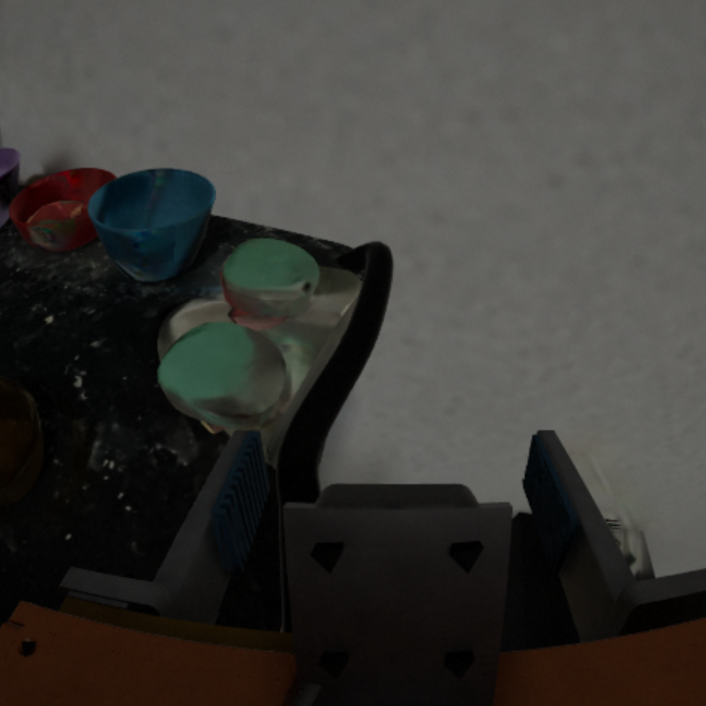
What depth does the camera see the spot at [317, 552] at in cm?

5.0 cm

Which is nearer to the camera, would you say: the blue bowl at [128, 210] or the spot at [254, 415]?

the spot at [254, 415]

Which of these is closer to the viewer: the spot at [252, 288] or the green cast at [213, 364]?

the green cast at [213, 364]

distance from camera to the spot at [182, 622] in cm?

7.5 cm

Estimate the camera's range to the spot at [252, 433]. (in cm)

14.7 cm

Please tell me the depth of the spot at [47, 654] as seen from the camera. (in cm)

6.0 cm

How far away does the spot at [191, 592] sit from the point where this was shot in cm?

9.3 cm

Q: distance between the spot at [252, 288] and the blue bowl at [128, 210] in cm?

19.3 cm

